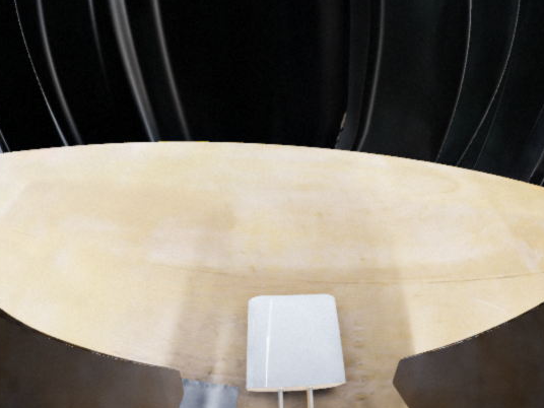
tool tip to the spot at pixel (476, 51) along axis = 131 millimeters
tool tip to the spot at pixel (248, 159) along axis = 172 millimeters
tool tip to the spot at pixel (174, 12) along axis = 115 millimeters
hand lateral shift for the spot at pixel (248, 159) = 22 millimeters left
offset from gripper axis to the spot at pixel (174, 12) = 86 millimeters left, 219 millimeters up
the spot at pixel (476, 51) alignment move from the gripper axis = 244 millimeters right, 233 millimeters up
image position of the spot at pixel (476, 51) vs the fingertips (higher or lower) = higher
